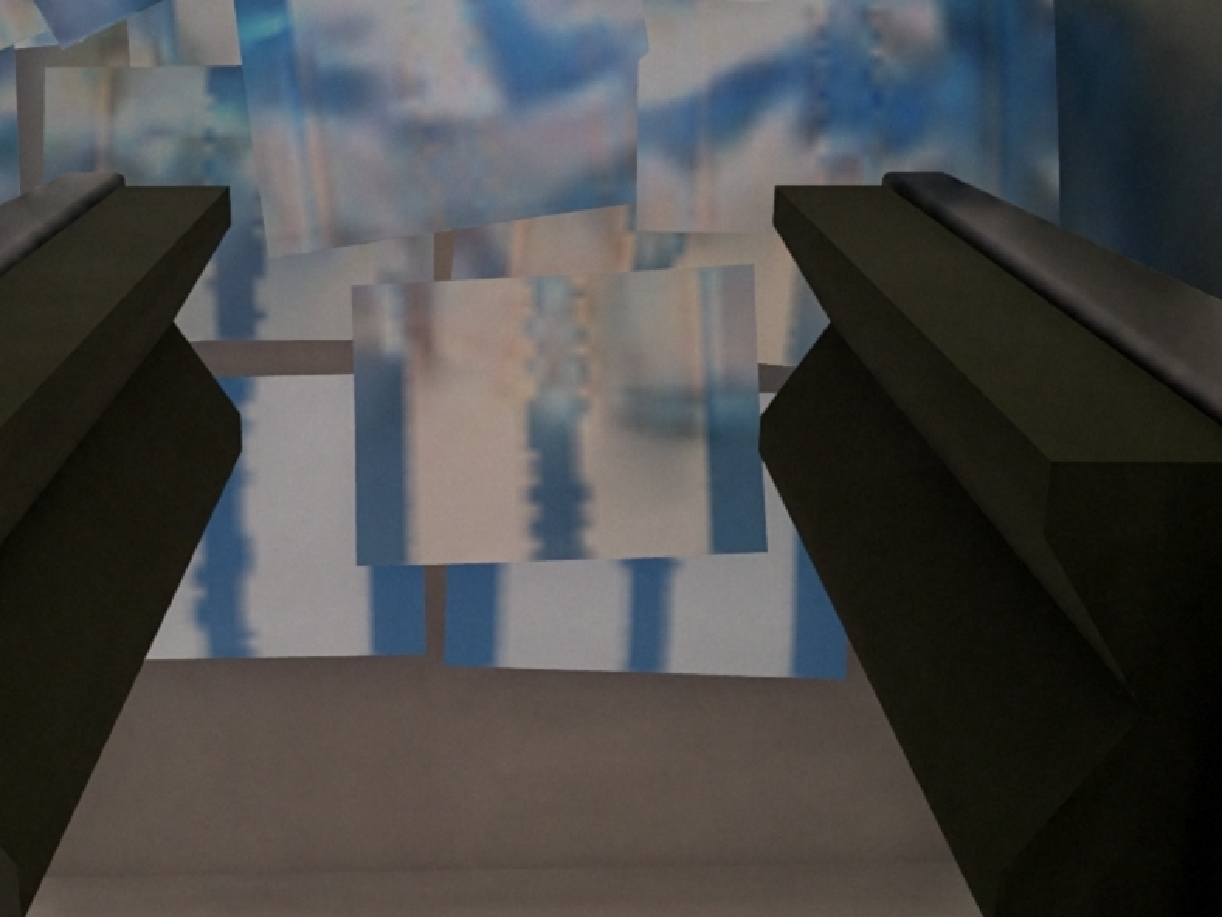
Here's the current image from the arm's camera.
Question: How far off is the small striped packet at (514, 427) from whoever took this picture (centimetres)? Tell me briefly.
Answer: The distance from the camera to the small striped packet at (514, 427) is 12.5 cm.

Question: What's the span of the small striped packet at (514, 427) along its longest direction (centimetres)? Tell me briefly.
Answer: Measured along its longest side, the small striped packet at (514, 427) is about 3.1 cm.

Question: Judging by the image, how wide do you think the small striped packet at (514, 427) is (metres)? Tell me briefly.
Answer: The real width of the small striped packet at (514, 427) is roughly 0.022 m.

